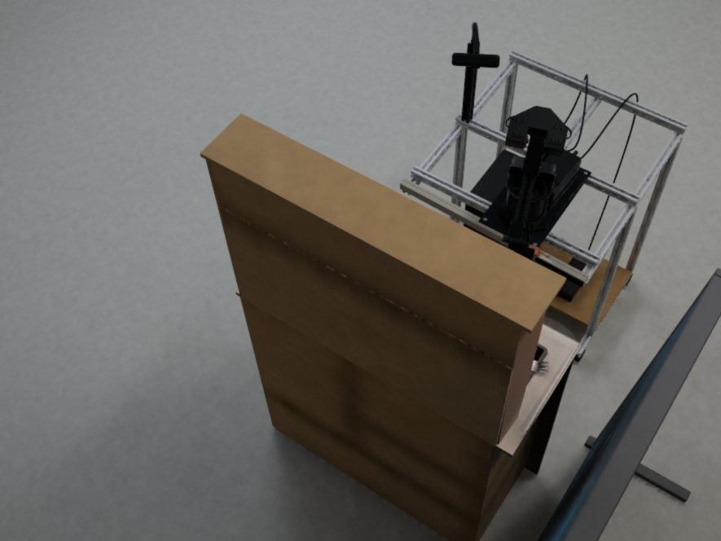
Prompt: distance camera the spot at (382, 43)
[m]
Response: 3.3

Prompt: the camera and the spot at (571, 373) less than 5.7 metres apart? Reply YES or NO.
Response: YES

Prompt: Distance of the spot at (156, 214) relative to the spot at (412, 227) (m)?
Response: 1.6

Prompt: From where this photo was taken, how far away is the spot at (453, 378) (m)?
Response: 1.6

Prompt: Please tell me the depth of the spot at (412, 227) as seen from the camera. [m]
Response: 1.5

